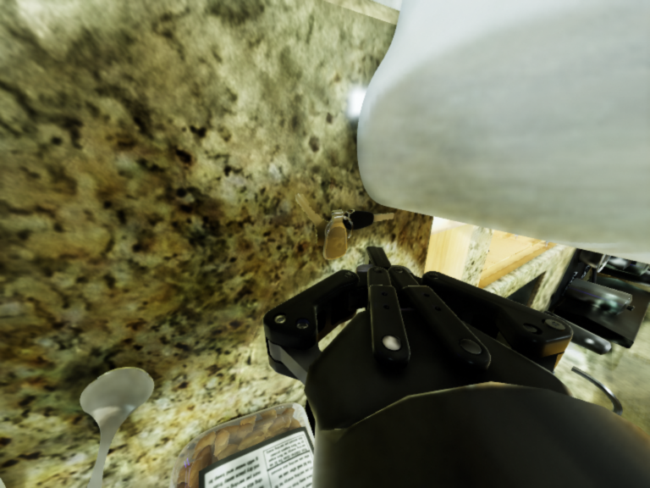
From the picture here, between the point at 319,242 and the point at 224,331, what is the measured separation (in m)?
0.102

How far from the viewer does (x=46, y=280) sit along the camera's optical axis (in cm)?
10.5

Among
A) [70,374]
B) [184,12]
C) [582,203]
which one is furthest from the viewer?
[70,374]

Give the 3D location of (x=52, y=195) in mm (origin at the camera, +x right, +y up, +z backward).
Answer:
(-126, 23, -97)

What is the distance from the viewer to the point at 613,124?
0.064 m

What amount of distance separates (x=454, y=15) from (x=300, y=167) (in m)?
0.114

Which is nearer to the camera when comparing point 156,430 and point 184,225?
point 184,225

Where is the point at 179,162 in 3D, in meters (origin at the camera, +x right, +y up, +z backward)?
(-0.081, 0.045, -0.115)

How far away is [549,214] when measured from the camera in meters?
0.089

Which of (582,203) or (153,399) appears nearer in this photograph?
(582,203)

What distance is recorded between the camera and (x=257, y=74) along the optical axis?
0.393ft

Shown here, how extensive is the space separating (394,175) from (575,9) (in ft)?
0.292

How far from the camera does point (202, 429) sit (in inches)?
7.15

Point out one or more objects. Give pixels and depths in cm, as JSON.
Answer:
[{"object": "metal spoon", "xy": [120, 398], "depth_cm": 13.8}]

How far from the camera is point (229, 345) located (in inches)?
6.61

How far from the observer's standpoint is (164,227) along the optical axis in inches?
4.78

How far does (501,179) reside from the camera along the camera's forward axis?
0.095 metres

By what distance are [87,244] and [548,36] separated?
0.712 feet
